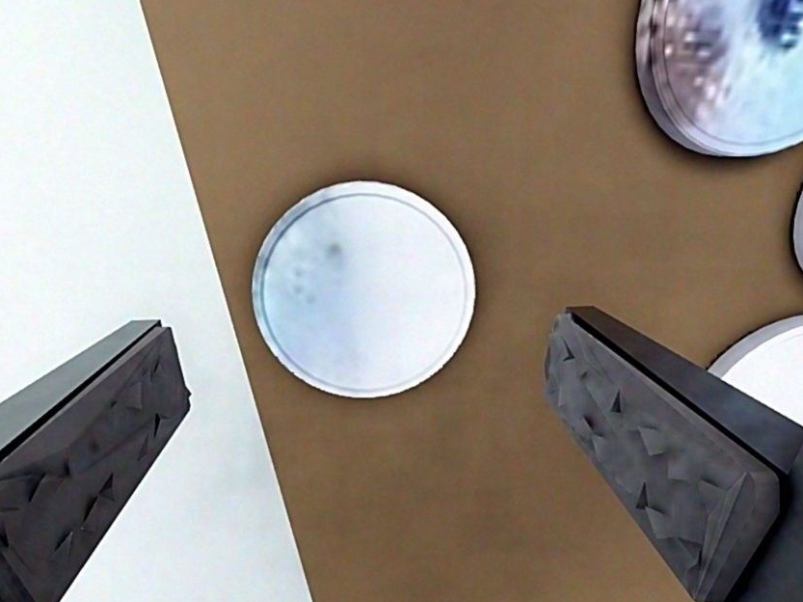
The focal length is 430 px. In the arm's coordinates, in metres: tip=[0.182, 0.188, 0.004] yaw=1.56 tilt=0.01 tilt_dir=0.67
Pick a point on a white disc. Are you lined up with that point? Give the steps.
White disc: pixel (385, 295)
Spot straight below the gripper: (364, 301)
Offset right in the image ≈ 0.004 m
Offset up in the image ≈ 0.001 m
Image right, in the arm's axes = (cos(yaw), sin(yaw)) = (cos(1.56), sin(1.56)) = (0.011, 1.000)
Image up, in the arm's axes = (-sin(yaw), cos(yaw)) = (-1.000, 0.011)
Move = offset right × image right + offset up × image up = 0.004 × (0.011, 1.000) + 0.001 × (-1.000, 0.011) = (-0.001, 0.004) m
Goal = tip + move = (0.182, 0.188) + (-0.001, 0.004) = (0.181, 0.192) m
Distance to move = √((-0.001)² + 0.004²) = 0.004 m
Lined up (within 0.02 m)? 0.004 < 0.02, so yes
